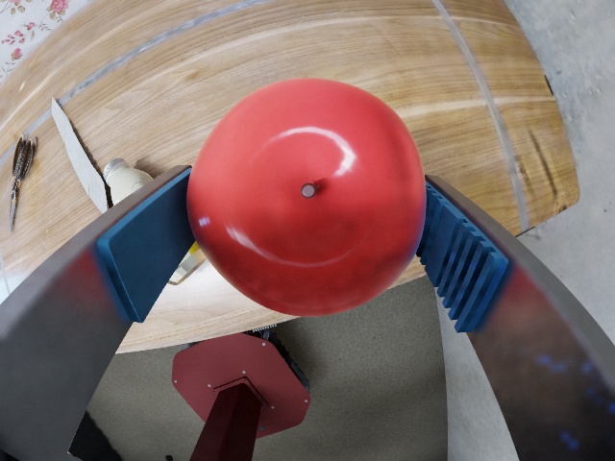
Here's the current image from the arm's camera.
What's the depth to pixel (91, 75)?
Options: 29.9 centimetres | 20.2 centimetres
29.9 centimetres
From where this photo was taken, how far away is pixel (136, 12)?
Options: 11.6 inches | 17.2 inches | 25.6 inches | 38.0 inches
11.6 inches
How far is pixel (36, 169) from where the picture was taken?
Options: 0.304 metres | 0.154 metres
0.304 metres
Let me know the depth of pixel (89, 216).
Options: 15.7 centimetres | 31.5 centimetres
31.5 centimetres
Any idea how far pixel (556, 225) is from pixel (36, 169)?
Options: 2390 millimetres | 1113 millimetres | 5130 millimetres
1113 millimetres
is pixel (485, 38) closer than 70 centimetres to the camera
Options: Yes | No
Yes
